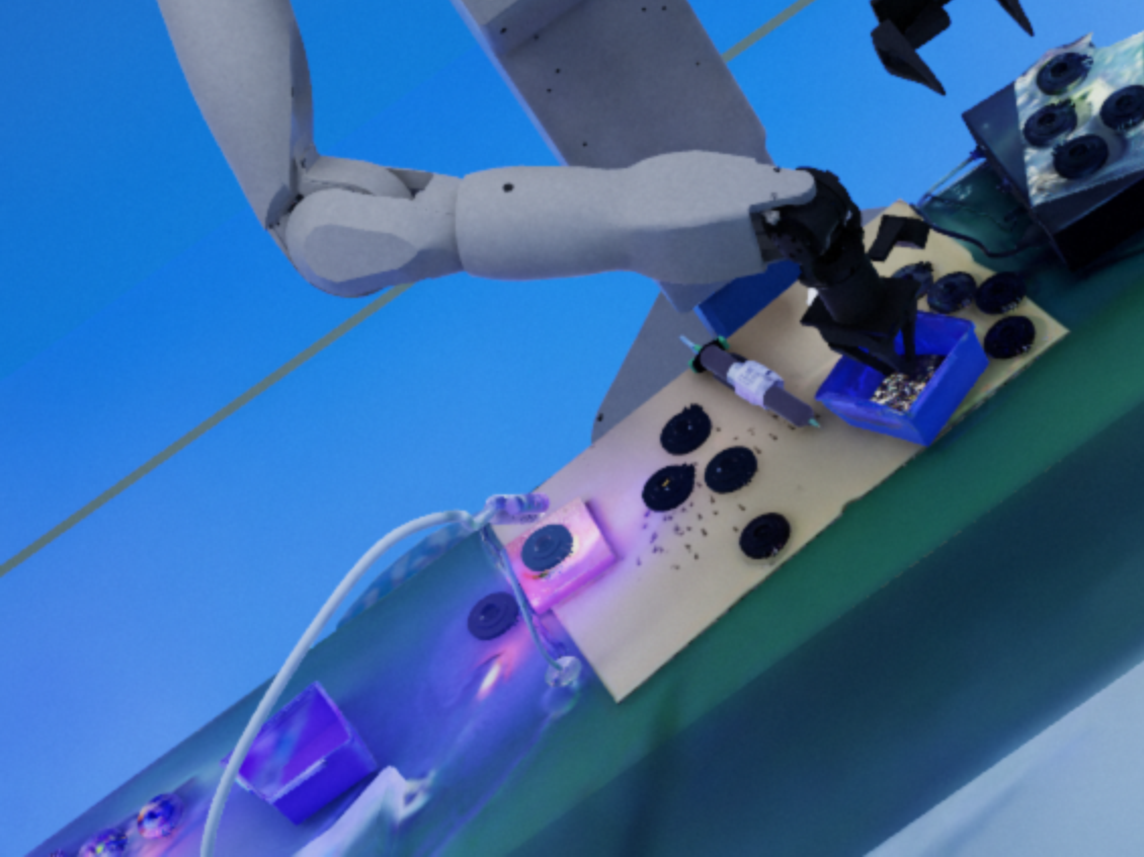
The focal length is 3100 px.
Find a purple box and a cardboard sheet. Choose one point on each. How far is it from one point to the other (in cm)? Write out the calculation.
Purple box: at (318, 764), depth ≈ 288.5 cm
Cardboard sheet: at (677, 556), depth ≈ 293.2 cm
Offset across the image ≈ 38.6 cm
Depth offset = 293.2 - 288.5 = 4.7 cm
Distance = sqrt(offset across the image^2 + depth offset^2) = sqrt(38.6^2 + 4.7^2) = 38.9 cm
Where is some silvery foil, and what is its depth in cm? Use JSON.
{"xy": [1132, 55], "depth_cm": 301.8}
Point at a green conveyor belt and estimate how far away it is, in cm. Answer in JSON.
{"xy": [1106, 515], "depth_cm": 272.6}
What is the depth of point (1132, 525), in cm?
270.4
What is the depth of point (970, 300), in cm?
297.0
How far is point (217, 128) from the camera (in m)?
2.829
